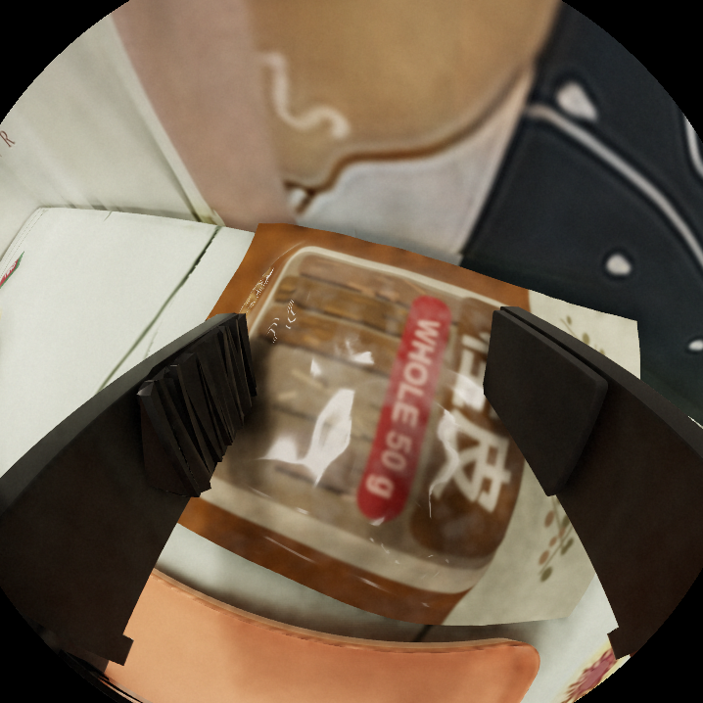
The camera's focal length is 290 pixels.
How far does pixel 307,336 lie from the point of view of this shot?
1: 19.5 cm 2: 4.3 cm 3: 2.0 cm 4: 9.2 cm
4: 9.2 cm
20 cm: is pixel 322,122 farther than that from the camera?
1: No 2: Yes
1: No
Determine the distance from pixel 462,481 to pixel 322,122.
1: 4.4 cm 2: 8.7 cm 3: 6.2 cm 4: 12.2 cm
4: 12.2 cm
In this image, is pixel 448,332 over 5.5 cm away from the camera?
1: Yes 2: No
1: Yes
